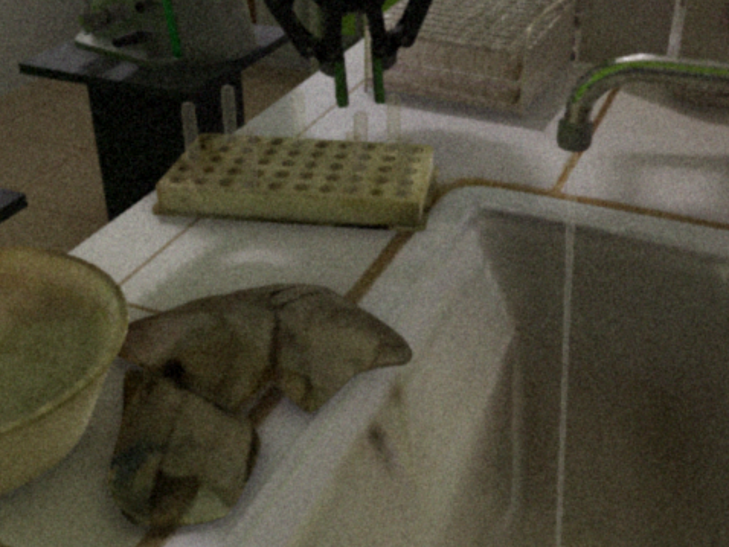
What's the distance to the cloth towel at pixel (171, 439) from the camera position?
=> Roughly 51.7 centimeters.
how far is the chrome tap at pixel (623, 69) from the cloth towel at pixel (171, 439) in real life
=> The distance is about 30.7 centimeters.
How far into the scene is the chrome tap at pixel (623, 69), counting from the camera?
=> The chrome tap at pixel (623, 69) sits about 47.0 centimeters away.
Depth to the point at (647, 297), please.
=> Roughly 76.0 centimeters from the viewpoint.
Depth estimate for the point at (517, 200), please.
=> I'd say 79.8 centimeters.
What is the true 3D distance from the point at (517, 200) to the point at (12, 339)?
=> Around 42.6 centimeters, point to point.
